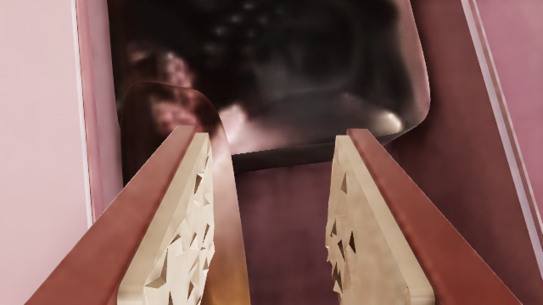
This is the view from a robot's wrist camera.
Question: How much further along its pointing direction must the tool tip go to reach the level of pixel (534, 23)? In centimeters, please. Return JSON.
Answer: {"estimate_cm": 2.9}

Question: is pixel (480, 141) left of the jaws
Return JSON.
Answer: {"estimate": false}

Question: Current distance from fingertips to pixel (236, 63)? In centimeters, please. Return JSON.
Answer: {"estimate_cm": 4.7}

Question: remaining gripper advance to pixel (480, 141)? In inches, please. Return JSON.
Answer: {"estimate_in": 1.3}

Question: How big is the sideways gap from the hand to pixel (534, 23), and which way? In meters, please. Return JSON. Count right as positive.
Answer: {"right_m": 0.059}

